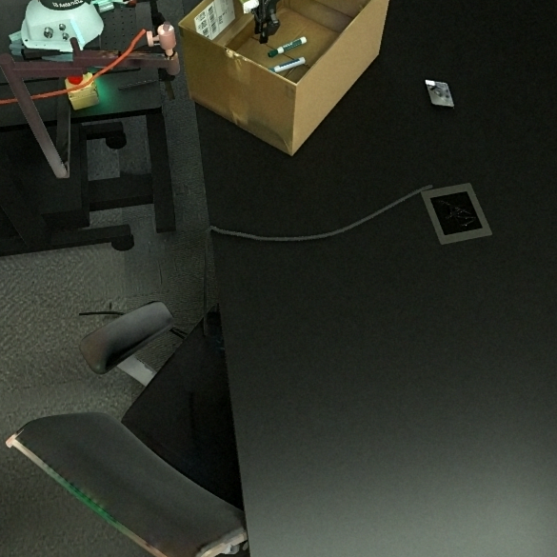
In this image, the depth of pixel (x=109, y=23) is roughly 1.81 m.
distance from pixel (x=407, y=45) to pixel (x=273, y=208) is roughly 0.71 m
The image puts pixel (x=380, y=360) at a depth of 1.43 m.
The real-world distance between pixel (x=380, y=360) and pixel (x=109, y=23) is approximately 1.23 m.
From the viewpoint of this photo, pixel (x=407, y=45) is 1.88 m away.
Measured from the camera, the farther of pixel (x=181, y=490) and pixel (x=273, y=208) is pixel (x=273, y=208).
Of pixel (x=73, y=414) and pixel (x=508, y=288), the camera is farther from pixel (x=508, y=288).
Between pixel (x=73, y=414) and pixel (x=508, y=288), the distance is 1.04 m.
